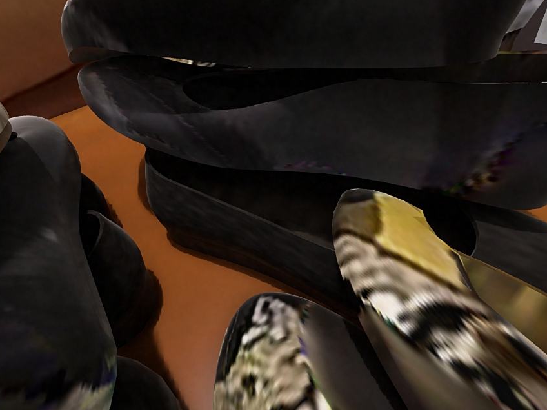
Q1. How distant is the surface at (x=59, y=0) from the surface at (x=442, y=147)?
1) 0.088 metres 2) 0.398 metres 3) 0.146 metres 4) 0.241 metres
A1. 2

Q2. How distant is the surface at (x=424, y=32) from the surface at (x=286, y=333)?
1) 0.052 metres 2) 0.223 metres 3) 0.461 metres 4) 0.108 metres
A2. 4

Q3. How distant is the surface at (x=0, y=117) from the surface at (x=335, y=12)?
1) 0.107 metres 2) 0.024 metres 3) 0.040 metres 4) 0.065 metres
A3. 1

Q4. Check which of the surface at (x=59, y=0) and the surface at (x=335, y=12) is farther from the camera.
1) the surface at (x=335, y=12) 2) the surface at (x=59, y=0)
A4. 2

